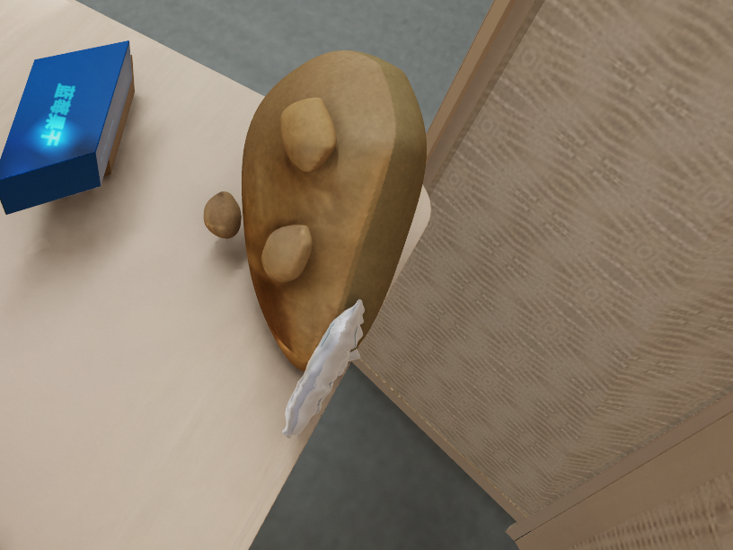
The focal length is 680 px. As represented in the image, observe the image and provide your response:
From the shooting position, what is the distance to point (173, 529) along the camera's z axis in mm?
466

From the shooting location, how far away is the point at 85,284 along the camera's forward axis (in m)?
0.535

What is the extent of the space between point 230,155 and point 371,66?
204 mm

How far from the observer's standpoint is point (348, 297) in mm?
500

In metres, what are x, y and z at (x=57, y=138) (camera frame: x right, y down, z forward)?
(-0.229, -0.102, 0.486)

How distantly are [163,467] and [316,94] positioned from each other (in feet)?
0.958

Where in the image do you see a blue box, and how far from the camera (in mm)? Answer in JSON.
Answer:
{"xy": [73, 100], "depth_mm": 506}

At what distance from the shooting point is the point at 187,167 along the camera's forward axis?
612mm

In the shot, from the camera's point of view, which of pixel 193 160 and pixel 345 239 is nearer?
pixel 345 239

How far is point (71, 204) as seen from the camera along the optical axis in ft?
1.853

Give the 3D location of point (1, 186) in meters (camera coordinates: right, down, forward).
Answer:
(-0.263, -0.064, 0.465)

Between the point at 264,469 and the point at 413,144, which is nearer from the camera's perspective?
the point at 413,144

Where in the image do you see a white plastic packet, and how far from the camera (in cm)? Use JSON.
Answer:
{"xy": [317, 385], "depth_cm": 46.7}

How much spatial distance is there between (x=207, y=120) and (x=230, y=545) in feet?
1.266

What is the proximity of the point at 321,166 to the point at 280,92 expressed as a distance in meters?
0.090

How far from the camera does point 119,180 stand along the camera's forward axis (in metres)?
0.588

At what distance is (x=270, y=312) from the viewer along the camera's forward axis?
1.693 feet

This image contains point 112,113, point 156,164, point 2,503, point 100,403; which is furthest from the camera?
point 156,164

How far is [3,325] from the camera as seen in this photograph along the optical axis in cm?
50.1
